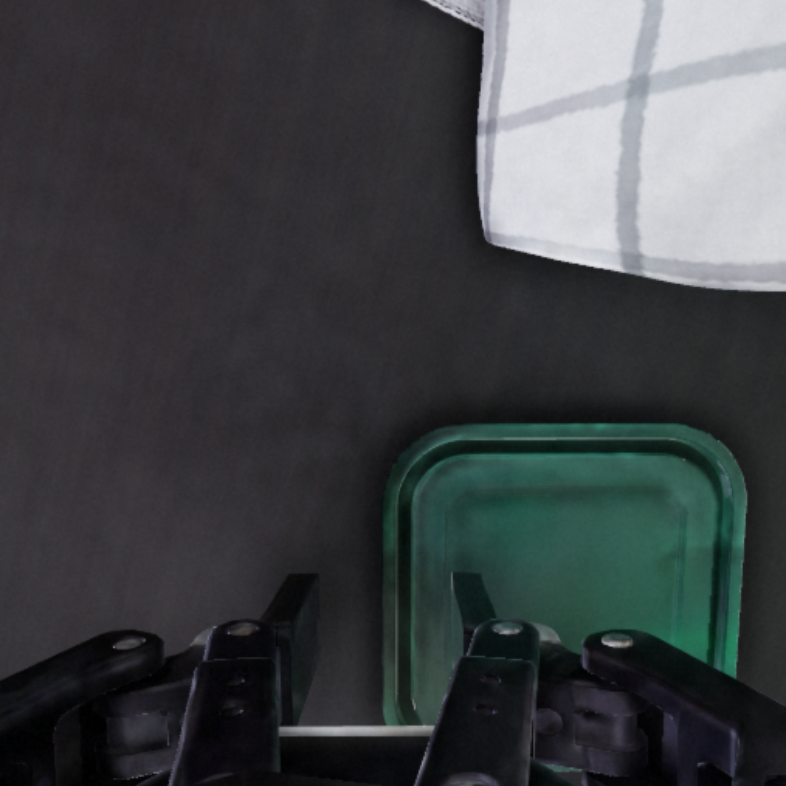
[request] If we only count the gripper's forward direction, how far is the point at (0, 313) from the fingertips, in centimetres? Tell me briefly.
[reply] Around 0.6 cm to go.
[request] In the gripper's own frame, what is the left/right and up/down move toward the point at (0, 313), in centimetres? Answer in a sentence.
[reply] It needs 9.2 cm to the left and 7.2 cm up.
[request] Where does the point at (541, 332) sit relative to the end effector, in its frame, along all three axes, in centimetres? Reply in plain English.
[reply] 3.9 cm to the right, 6.7 cm up and 1.3 cm forward from the fingertips.
